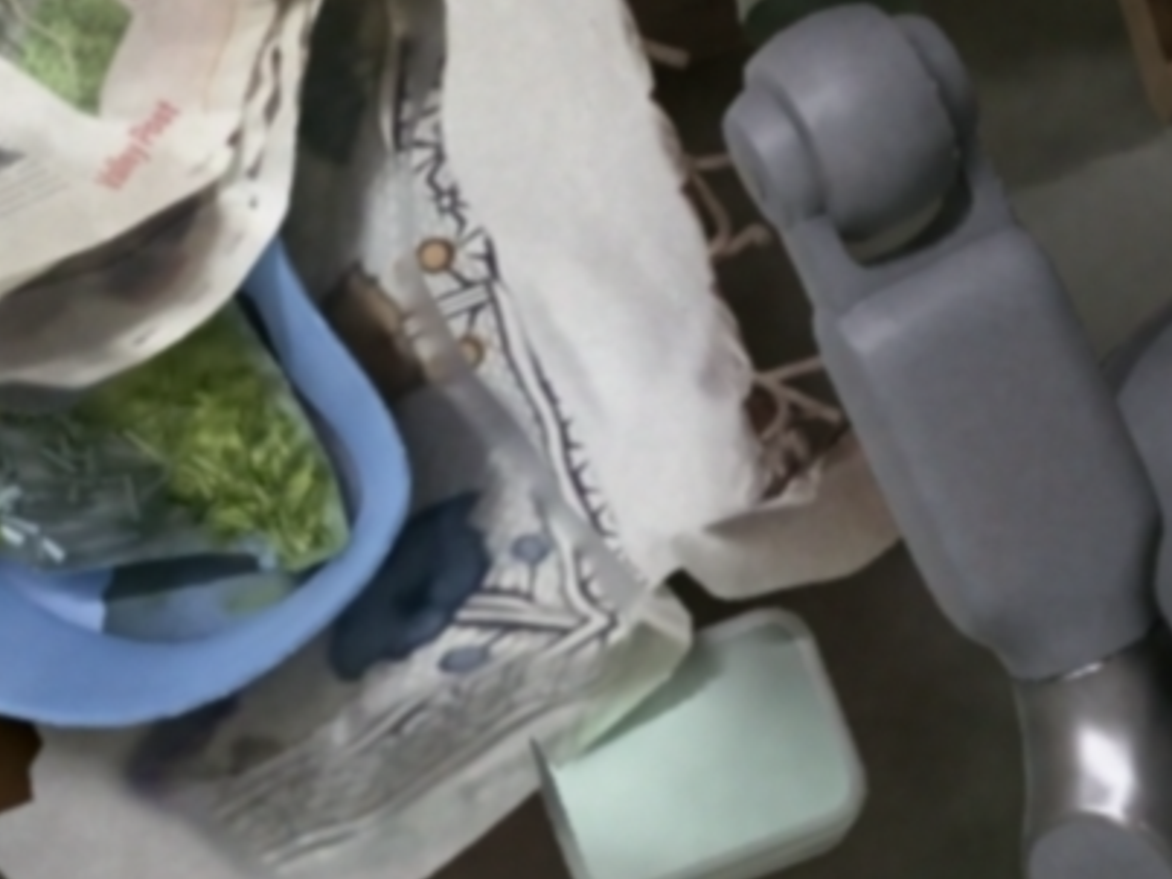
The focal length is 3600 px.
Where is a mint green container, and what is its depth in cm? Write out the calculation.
Location: (679, 758)
Opposite edges: (553, 821), (842, 710)
Span in pixels = sqrt((842 - 553)**2 + (821 - 710)**2) = 310 px
True span ~ 17.5 cm
Depth = focal length * true span / span in pixels = 3600 * 17.5 / 310 = 203.2 cm
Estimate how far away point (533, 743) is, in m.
2.042
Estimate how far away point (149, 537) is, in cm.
208.3
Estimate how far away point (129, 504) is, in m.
2.077
